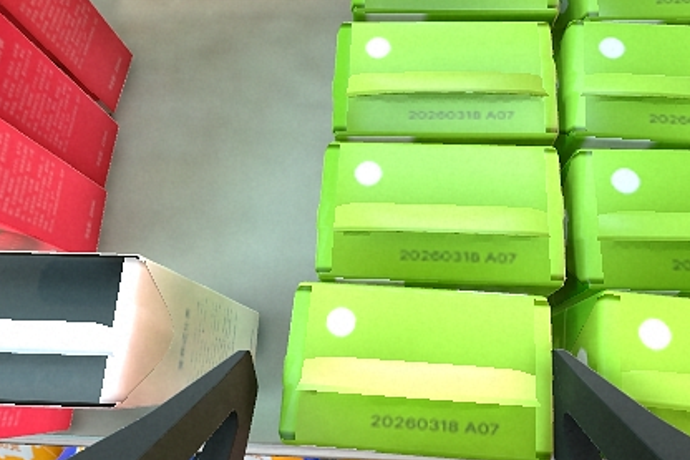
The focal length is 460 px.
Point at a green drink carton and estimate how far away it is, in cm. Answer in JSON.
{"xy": [352, 351], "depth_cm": 11.1}
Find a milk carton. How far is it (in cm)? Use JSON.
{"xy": [87, 309], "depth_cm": 11.7}
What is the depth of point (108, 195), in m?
0.24
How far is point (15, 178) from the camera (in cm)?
18.4
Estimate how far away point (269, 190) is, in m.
0.24
